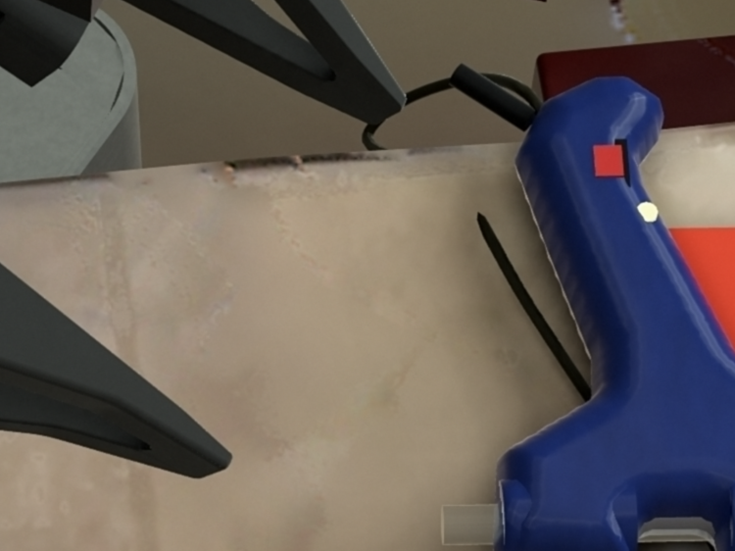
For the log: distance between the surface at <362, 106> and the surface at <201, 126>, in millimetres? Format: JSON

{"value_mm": 1186}

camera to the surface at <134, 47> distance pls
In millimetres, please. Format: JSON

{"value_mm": 1869}

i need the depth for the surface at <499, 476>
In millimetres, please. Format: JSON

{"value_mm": 862}

